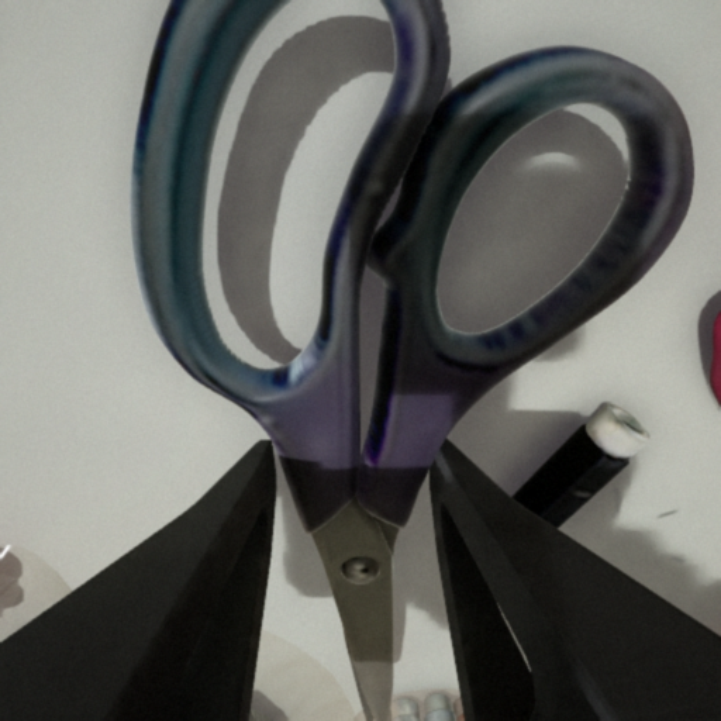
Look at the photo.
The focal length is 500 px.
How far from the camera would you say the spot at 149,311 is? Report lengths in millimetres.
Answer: Roughly 86 mm.
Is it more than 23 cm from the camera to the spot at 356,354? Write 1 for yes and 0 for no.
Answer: 0
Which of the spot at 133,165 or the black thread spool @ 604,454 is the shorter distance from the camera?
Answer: The spot at 133,165.
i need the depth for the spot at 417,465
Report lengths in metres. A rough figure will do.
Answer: Roughly 0.11 m.
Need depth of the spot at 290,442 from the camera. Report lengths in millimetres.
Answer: Roughly 102 mm.
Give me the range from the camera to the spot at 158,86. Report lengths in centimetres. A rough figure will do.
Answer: Roughly 7 cm.
